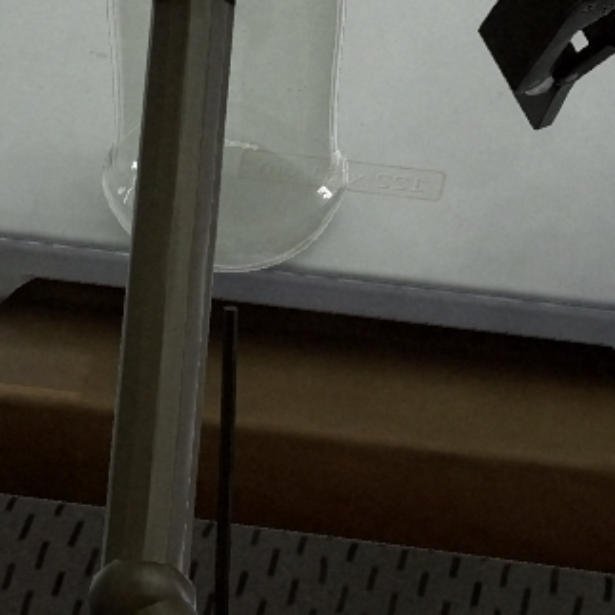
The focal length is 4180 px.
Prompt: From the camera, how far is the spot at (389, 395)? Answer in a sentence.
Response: The spot at (389, 395) is at a depth of 153 cm.

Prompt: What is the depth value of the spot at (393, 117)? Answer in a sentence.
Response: The camera's distance to the spot at (393, 117) comes out to 158 cm.

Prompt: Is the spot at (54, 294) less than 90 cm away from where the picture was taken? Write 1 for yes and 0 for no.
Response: 0

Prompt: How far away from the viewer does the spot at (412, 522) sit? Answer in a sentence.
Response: The spot at (412, 522) appears at a camera distance of 154 cm.

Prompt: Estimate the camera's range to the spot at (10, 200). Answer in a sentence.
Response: The image puts the spot at (10, 200) at a depth of 154 cm.

